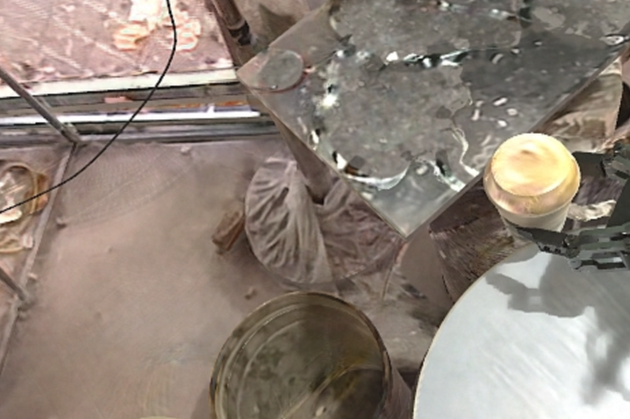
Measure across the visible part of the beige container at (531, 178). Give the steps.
True size ≈ 7.9 cm
Opposite edges: (525, 227), (537, 133)
Size in pixels = √((537 - 525)² + (227 - 133)²) = 95 px
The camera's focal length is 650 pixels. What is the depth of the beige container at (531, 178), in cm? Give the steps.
Depth = focal length × true size / size in pixels = 650 × 7.9 / 95 = 54.1 cm
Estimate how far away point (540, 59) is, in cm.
75.2
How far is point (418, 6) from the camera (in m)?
0.825
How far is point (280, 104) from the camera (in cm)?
80.3
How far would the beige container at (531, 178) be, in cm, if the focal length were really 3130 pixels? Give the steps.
Depth = focal length × true size / size in pixels = 3130 × 7.9 / 95 = 260.3 cm
